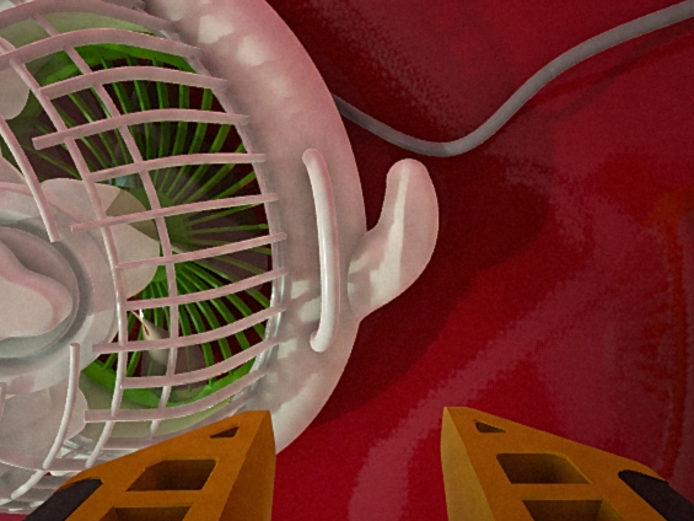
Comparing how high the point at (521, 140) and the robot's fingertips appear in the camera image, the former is higher.
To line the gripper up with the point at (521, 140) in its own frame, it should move 0.073 m to the right and 0.030 m up.
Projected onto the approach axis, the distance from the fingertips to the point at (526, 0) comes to 0.156 m.
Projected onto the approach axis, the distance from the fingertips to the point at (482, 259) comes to 0.128 m.
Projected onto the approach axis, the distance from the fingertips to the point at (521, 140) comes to 0.140 m.
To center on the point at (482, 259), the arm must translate right.
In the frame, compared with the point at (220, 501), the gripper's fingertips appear higher.
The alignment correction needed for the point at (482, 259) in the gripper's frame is 0.061 m to the right and 0.023 m down.
